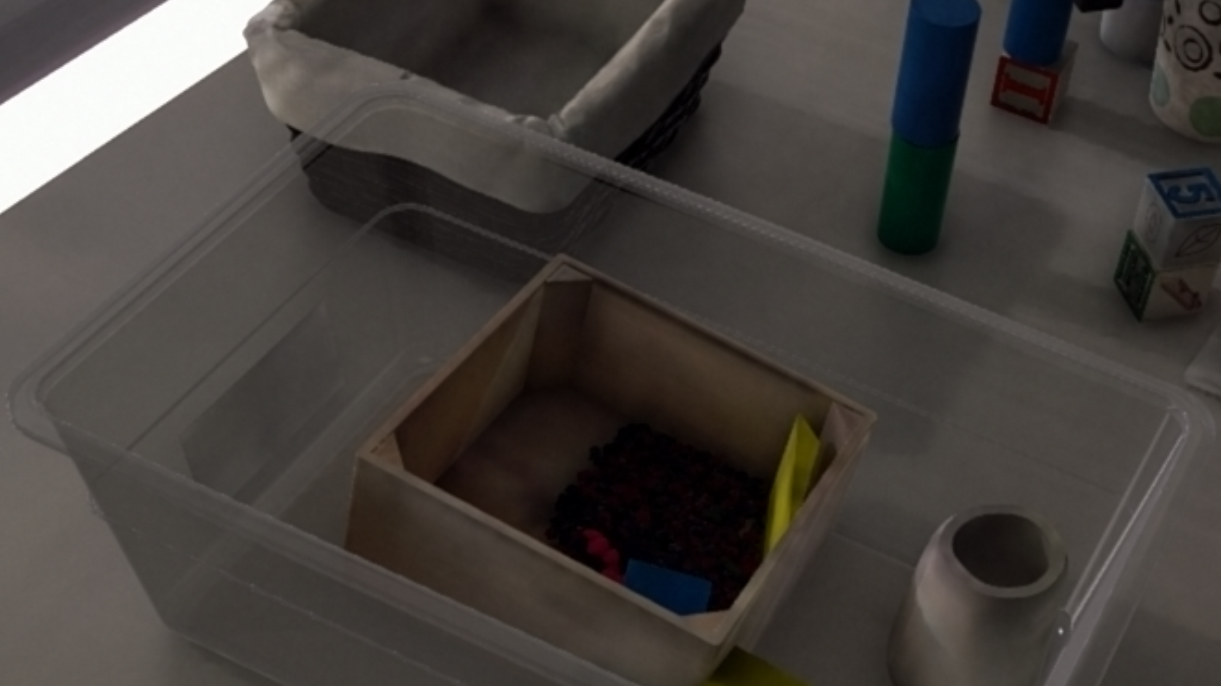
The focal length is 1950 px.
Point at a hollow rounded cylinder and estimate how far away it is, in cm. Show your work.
Location: (974, 649)
Edges: (904, 592), (1052, 637)
Size in the image = sqrt((1052 - 904)^2 + (637 - 592)^2) = 155 px
True size ≈ 5.2 cm
Distance from the camera = focal length * true size / size in the image = 1950 * 5.2 / 155 = 65.4 cm
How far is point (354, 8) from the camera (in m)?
0.825
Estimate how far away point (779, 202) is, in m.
0.870
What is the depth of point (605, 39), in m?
0.911
